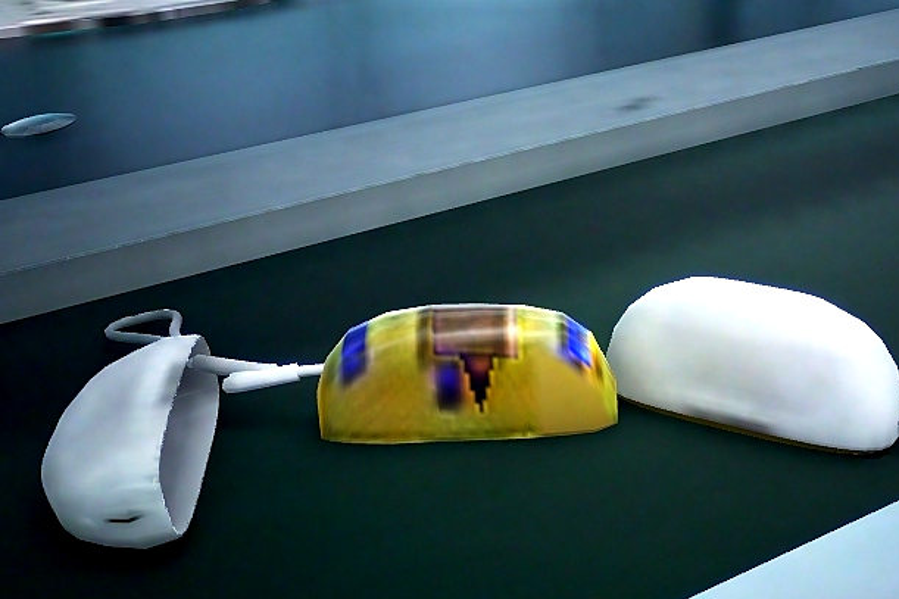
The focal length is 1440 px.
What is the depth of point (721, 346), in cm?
42.1
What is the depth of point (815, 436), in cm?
41.4
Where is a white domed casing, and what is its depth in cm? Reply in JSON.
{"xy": [706, 333], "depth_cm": 42.3}
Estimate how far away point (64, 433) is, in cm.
39.4
